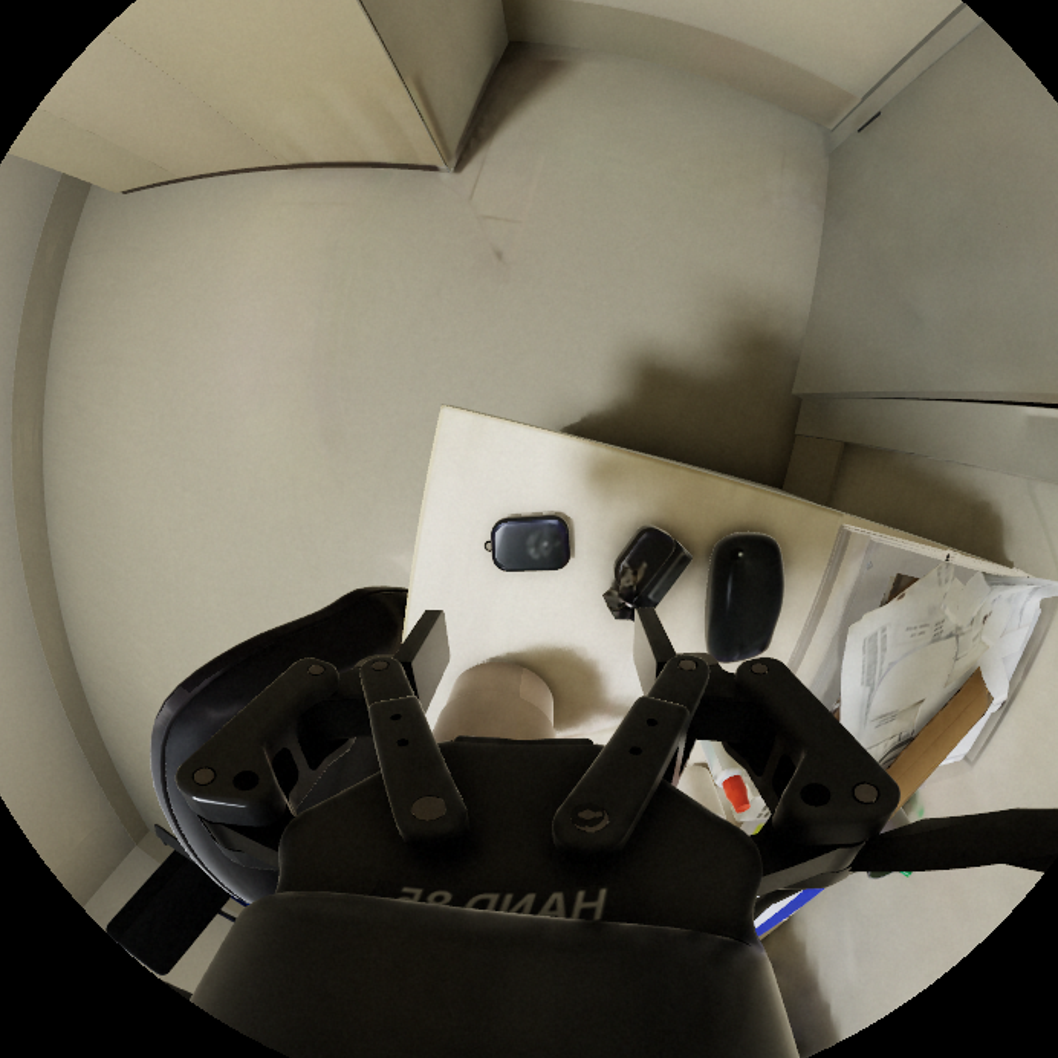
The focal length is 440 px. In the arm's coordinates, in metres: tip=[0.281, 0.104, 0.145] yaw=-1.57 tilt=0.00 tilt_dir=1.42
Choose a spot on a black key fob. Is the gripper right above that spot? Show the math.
Black key fob: at (506, 540)
Spot straight below the gripper: (550, 527)
Gap right in the picture ≈ -0.031 m
Gap up in the picture ≈ -0.009 m
Picture right, in the arm's axes = (cos(yaw), sin(yaw)) = (cos(-1.57), sin(-1.57)) = (0.001, -1.000)
Picture up, in the arm's axes = (-sin(yaw), cos(yaw)) = (1.000, 0.001)
Move = gap right × picture right + gap up × picture up = -0.031 × (0.001, -1.000) + (-0.009) × (1.000, 0.001) = (-0.009, 0.031) m
Target = tip + move = (0.281, 0.104) + (-0.009, 0.031) = (0.272, 0.135) m
Distance to move = √((-0.009)² + 0.031²) = 0.032 m
Lined up (within 0.02 m)? 0.032 ≥ 0.02, so no
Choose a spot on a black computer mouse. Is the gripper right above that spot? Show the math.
Black computer mouse: at (751, 564)
Spot straight below the gripper: (550, 527)
Gap right in the picture ≈ 0.141 m
Gap up in the picture ≈ -0.028 m
Picture right, in the arm's axes = (cos(yaw), sin(yaw)) = (cos(-1.57), sin(-1.57)) = (0.001, -1.000)
Picture up, in the arm's axes = (-sin(yaw), cos(yaw)) = (1.000, 0.001)
Move = gap right × picture right + gap up × picture up = 0.141 × (0.001, -1.000) + (-0.028) × (1.000, 0.001) = (-0.028, -0.141) m
Target = tip + move = (0.281, 0.104) + (-0.028, -0.141) = (0.253, -0.037) m
Distance to move = √((-0.028)² + (-0.141)²) = 0.144 m
Lined up (within 0.02 m)? 0.144 ≥ 0.02, so no
